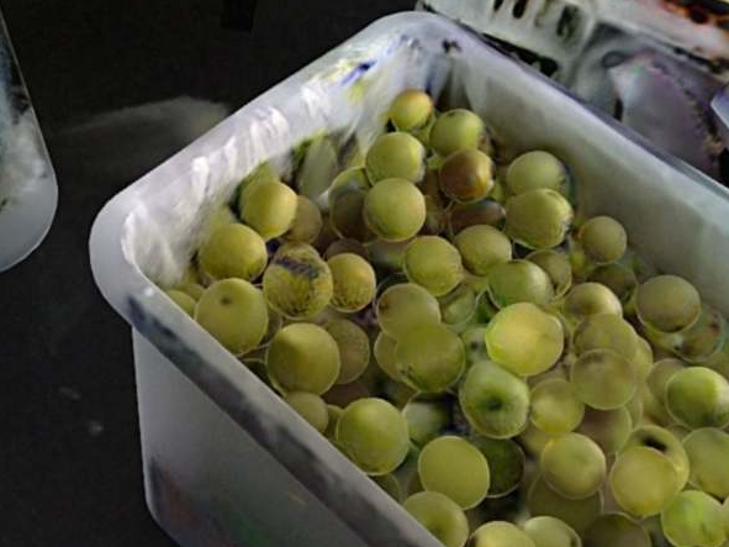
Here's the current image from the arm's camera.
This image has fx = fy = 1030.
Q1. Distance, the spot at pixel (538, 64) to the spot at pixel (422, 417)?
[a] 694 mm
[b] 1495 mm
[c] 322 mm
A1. [c] 322 mm

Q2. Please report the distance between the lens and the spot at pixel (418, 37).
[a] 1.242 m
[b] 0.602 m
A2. [b] 0.602 m

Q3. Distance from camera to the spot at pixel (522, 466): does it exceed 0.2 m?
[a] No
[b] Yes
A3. [b] Yes

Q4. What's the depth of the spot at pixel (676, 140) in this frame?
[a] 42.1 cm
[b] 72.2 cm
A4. [b] 72.2 cm

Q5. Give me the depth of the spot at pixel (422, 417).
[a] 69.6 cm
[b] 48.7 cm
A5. [b] 48.7 cm

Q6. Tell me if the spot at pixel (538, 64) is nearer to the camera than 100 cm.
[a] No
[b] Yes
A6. [b] Yes

